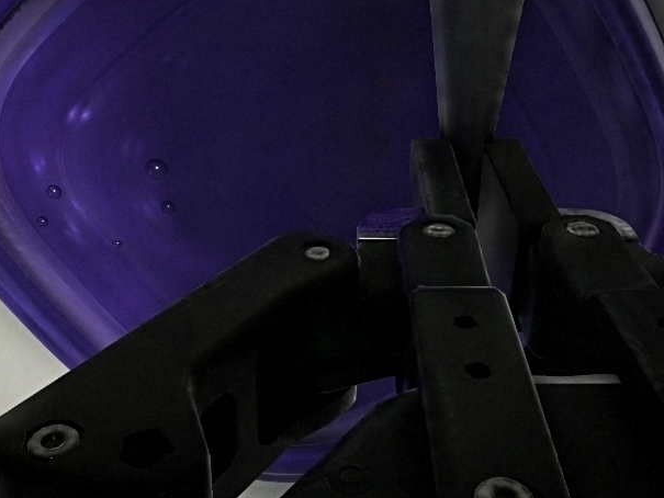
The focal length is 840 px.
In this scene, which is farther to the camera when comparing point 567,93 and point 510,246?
point 567,93

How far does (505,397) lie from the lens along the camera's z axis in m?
0.09

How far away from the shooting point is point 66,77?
0.637 ft

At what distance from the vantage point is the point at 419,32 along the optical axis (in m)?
0.19

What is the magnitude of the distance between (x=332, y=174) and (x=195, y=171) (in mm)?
34

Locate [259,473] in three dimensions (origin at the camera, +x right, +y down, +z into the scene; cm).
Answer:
(-1.0, 3.1, 11.6)

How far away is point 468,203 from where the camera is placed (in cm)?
13.8

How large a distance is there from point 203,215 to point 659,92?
111mm

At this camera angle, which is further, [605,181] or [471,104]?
[605,181]

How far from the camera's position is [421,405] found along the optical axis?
3.50 inches

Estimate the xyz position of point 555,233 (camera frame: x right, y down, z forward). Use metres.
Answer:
(0.033, -0.002, 0.124)

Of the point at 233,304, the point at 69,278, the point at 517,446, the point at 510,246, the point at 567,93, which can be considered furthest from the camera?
the point at 69,278

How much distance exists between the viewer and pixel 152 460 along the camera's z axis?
86 mm

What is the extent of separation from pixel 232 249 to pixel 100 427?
0.433 ft

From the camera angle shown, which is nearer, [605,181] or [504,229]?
[504,229]

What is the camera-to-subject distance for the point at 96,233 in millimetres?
215

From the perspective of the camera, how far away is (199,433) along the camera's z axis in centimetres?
8.7

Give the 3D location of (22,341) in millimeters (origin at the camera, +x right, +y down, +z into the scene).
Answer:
(-86, 26, 233)

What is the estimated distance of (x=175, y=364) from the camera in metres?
0.10

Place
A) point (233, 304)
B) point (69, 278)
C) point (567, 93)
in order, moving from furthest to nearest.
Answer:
point (69, 278), point (567, 93), point (233, 304)

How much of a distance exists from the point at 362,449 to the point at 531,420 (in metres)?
0.02

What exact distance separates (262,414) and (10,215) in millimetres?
120

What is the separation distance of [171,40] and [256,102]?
0.02 metres
